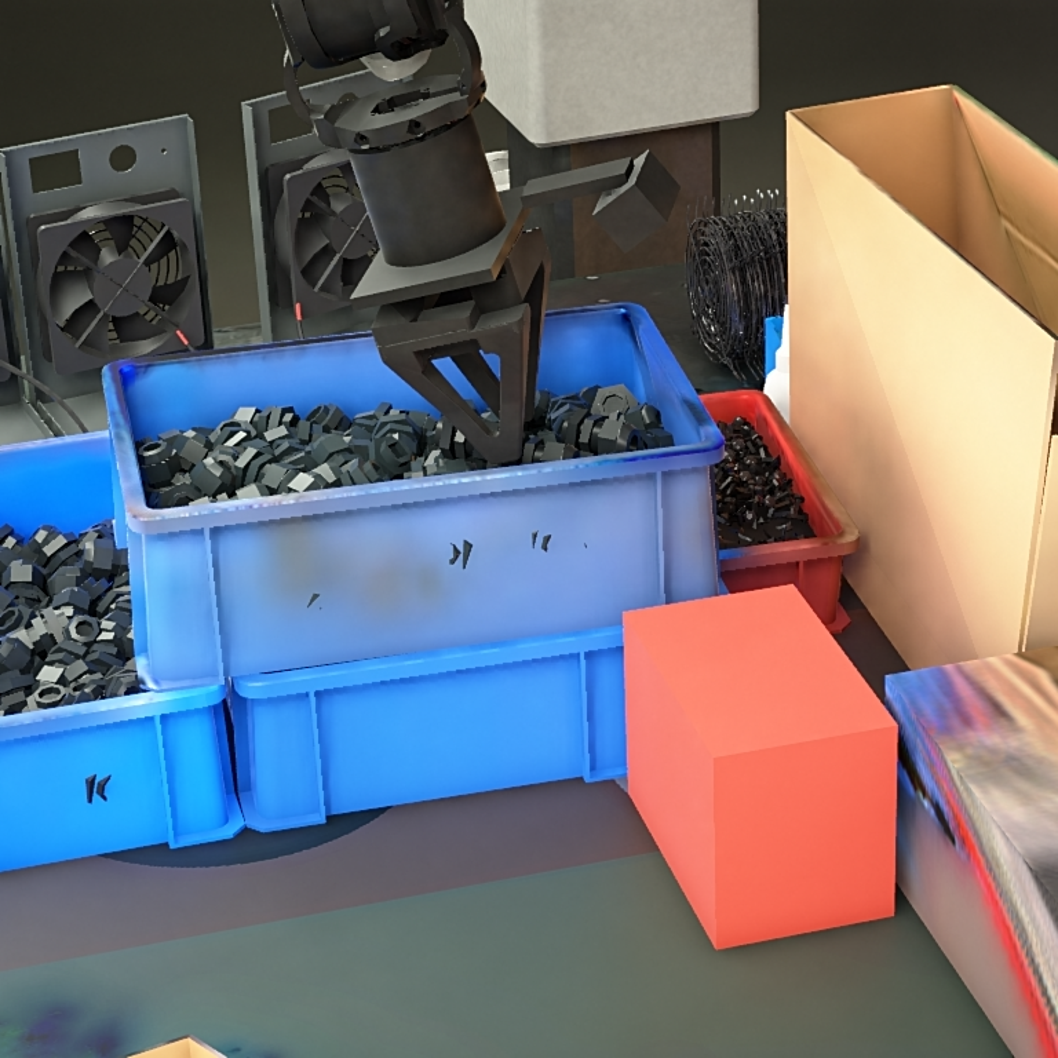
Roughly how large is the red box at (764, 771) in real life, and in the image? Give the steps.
Real size ≈ 15.9 cm
Opposite edges: (735, 593), (792, 935)
Size in the image = √((792 - 735)² + (935 - 593)²) = 347 px
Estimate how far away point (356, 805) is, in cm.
136.6
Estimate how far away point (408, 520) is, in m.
1.314
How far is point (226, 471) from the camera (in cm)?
137.2
